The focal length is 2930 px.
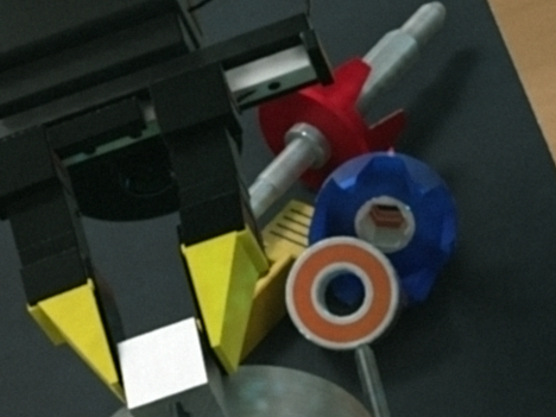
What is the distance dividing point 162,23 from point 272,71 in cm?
3.7

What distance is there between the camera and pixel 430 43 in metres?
1.28

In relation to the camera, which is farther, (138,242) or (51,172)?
(138,242)

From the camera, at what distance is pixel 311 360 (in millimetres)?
1166

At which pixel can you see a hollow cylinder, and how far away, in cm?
(330,334), 114.1 cm

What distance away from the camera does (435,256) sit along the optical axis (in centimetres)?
116.9

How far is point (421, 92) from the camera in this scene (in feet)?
4.14

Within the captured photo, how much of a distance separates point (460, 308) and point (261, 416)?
1.060 ft

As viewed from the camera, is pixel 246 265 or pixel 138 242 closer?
pixel 246 265

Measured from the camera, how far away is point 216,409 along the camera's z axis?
839 millimetres

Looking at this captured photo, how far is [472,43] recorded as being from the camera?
127.4 centimetres

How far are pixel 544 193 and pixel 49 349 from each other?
0.21 m

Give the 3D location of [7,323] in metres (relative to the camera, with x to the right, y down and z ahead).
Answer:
(-0.113, 0.048, 1.233)

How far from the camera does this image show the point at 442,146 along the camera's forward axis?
1233 mm

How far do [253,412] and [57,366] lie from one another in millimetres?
365

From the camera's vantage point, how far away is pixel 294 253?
117.9cm

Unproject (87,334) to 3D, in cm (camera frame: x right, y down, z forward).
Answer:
(-5.5, 3.6, 85.1)
